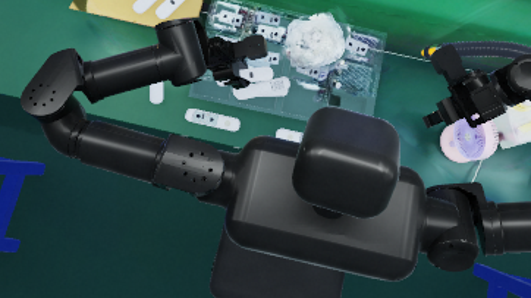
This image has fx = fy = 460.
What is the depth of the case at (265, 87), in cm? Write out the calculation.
Actual size ~ 15.0 cm
Endpoints: (236, 94), (289, 82)
Size in the image = sqrt((289 - 236)**2 + (94 - 82)**2) = 54 px
Depth = focal length * actual size / size in the image = 460 * 15.0 / 54 = 127.8 cm
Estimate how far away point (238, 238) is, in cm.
75.8
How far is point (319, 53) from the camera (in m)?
1.273
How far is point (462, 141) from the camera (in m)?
1.143
